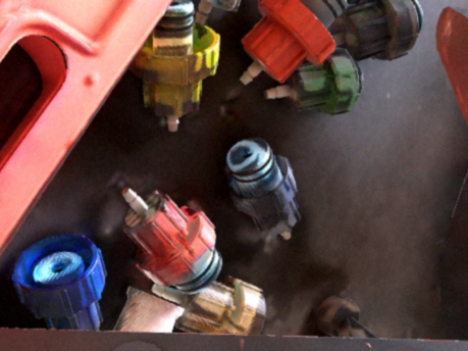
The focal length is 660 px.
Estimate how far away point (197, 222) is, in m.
0.430
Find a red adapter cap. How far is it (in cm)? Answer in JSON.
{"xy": [276, 35], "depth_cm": 45.1}
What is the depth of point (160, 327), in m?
0.430
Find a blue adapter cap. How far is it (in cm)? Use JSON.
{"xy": [70, 296], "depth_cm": 37.5}
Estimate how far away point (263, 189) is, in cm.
46.3
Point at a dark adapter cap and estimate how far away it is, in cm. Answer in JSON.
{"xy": [256, 186], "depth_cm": 46.1}
